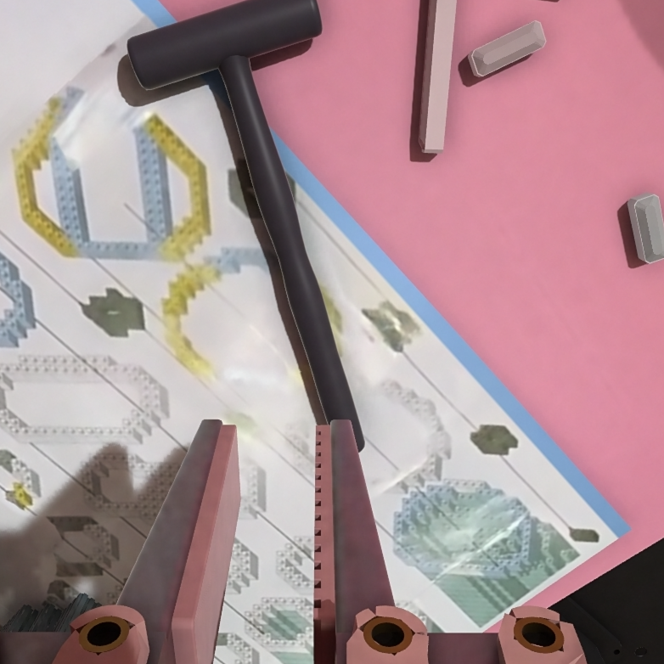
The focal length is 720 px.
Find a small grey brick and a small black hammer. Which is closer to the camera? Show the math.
Small grey brick: at (654, 224), depth ≈ 21.6 cm
Small black hammer: at (171, 45), depth ≈ 19.0 cm
Comparison: 19.0 < 21.6
Closer: small black hammer
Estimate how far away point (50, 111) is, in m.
0.209
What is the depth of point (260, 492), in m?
0.255
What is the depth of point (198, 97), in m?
0.208
